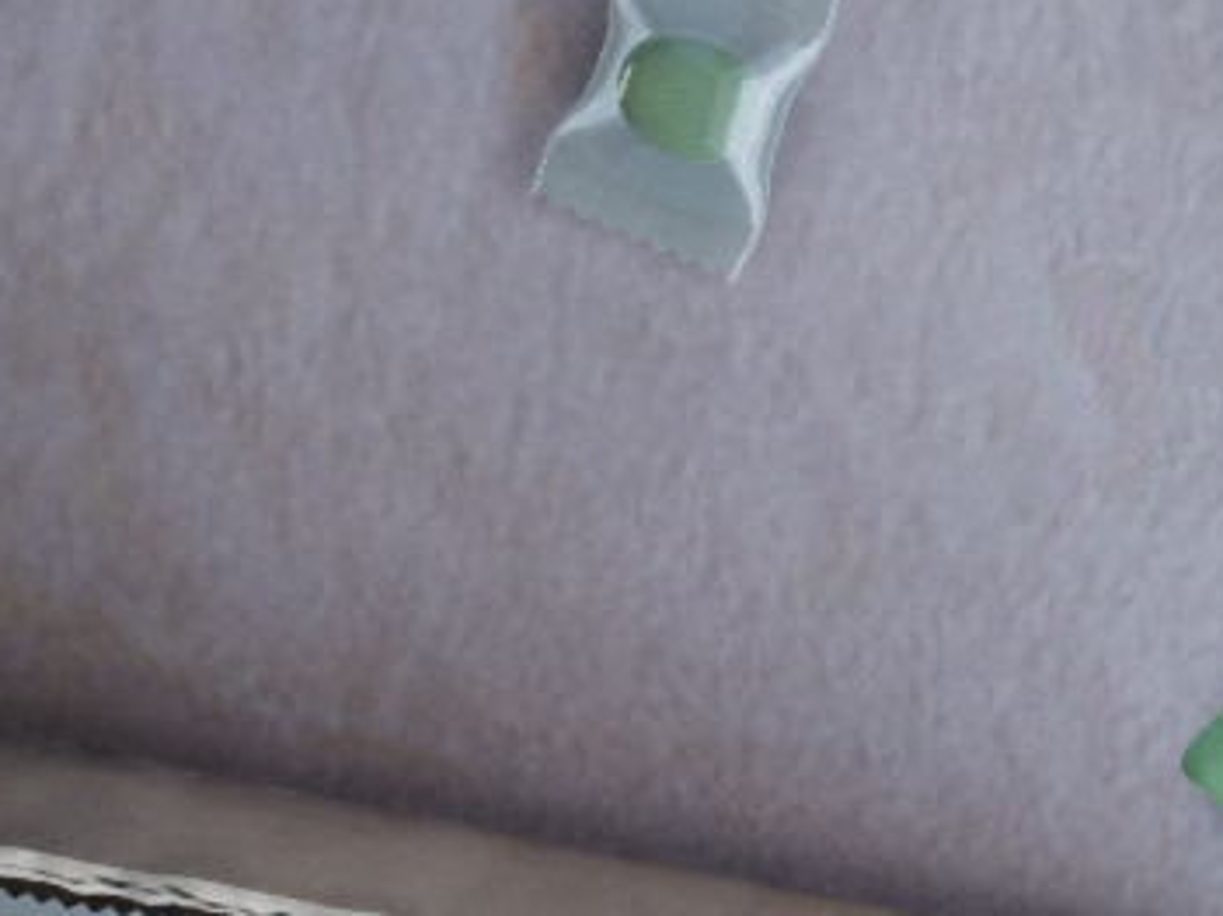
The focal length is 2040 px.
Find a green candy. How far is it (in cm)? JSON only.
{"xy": [705, 189], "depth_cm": 24.8}
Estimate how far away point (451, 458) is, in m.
0.262
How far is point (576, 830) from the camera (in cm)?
27.9
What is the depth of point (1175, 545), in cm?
27.3
